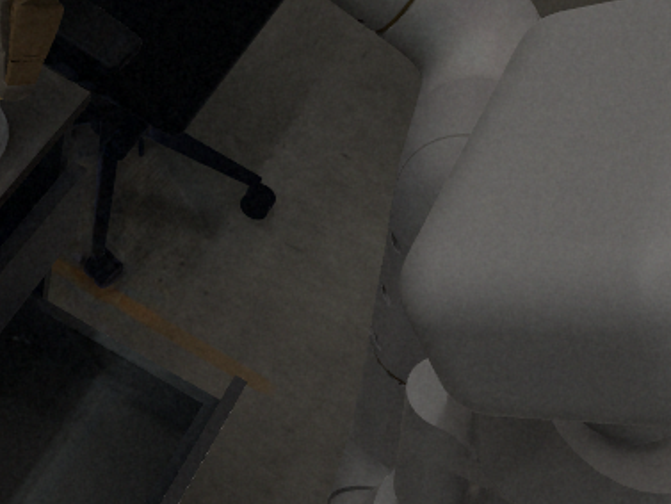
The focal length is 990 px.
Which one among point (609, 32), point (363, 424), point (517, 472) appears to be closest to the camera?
point (609, 32)

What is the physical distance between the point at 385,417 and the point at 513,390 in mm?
461

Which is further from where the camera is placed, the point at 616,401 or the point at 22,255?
the point at 22,255

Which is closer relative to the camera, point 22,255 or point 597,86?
point 597,86

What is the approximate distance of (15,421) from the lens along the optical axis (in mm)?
1320

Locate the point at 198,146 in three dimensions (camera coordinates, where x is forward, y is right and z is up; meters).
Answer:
(2.000, -0.278, 0.213)

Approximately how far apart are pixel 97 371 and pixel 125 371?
0.060m

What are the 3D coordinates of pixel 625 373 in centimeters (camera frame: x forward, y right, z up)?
(39.5, 11.3, -4.7)

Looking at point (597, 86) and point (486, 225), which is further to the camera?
point (597, 86)

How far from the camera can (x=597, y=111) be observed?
452 mm

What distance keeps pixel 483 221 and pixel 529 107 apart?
0.270 feet

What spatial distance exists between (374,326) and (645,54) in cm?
40.5

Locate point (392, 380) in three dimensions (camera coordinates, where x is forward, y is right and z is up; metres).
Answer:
(0.836, 0.048, -0.108)

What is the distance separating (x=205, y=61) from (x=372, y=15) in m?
0.929

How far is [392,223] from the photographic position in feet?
2.397

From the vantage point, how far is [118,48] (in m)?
1.318

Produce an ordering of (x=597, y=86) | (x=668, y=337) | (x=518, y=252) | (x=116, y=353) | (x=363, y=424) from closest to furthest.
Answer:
(x=668, y=337) < (x=518, y=252) < (x=597, y=86) < (x=363, y=424) < (x=116, y=353)

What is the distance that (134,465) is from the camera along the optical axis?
52.78 inches

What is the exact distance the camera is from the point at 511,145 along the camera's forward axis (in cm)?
45.9

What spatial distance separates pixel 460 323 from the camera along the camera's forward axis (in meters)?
0.416

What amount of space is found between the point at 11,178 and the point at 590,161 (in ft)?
2.229

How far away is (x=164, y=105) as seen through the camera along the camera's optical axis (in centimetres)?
157.0

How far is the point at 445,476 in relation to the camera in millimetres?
662
